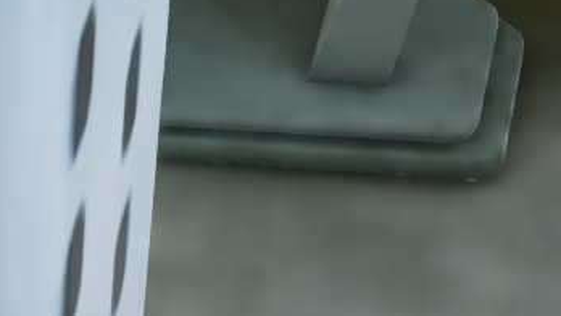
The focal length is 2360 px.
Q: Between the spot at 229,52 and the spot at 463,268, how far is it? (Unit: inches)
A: 6.5 inches
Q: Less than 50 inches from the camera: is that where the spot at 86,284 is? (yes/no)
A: yes
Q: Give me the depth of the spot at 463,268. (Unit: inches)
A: 39.5 inches
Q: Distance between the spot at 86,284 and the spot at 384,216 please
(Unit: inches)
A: 14.2 inches
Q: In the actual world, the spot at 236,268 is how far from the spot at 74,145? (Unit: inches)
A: 15.6 inches
